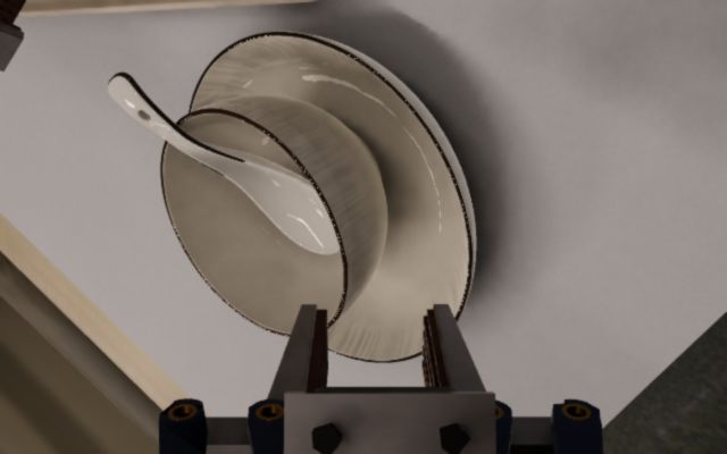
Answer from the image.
Which way is the point at (217, 166) from the hand, and how far along each of the hand's axes?
7.3 cm left, 1.1 cm up and 15.2 cm forward

If I want the fingers aimed exactly at the point at (677, 19), how do I shift them without going forward?
10.9 cm right and 8.4 cm up

Fingers closer to the point at (207, 314) or the white ceramic spoon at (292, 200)?
the white ceramic spoon

What's the along-axis gap between the gripper tips and the point at (677, 19)?
about 8.3 cm

